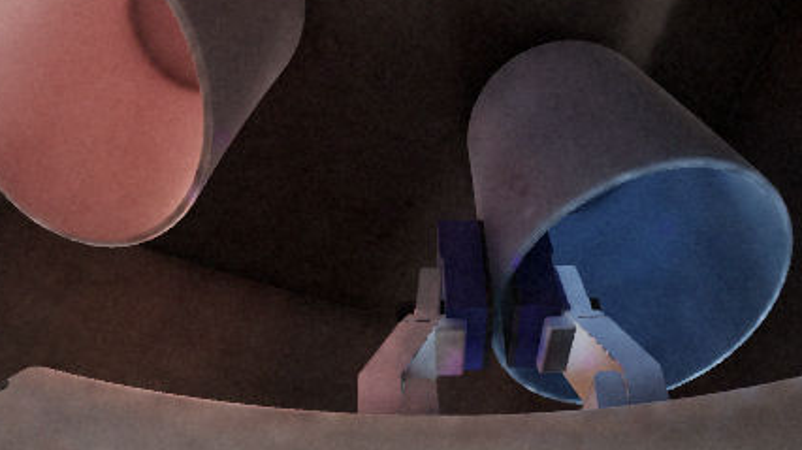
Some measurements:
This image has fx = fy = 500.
Input: What movement along the gripper's own three axes takes its tips to the pink cup at (155, 17)? Use a full sentence.
Output: From the current fingertip position, the pink cup at (155, 17) is reached by moving 126 mm left, 52 mm up and 73 mm forward.
